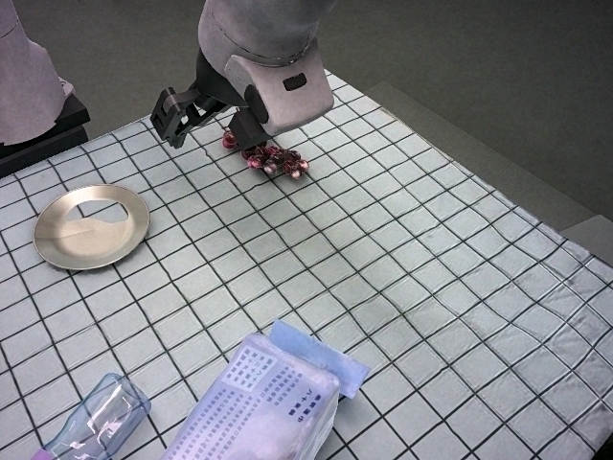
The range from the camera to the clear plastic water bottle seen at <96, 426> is 18.7 inches.
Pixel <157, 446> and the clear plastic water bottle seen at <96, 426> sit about 2.7 inches from each other.
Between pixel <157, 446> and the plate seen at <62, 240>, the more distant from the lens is the plate seen at <62, 240>.
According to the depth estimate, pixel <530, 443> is 20.8 inches from the camera.
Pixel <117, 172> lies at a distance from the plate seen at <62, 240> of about 4.9 inches.
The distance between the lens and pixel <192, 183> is 29.1 inches.
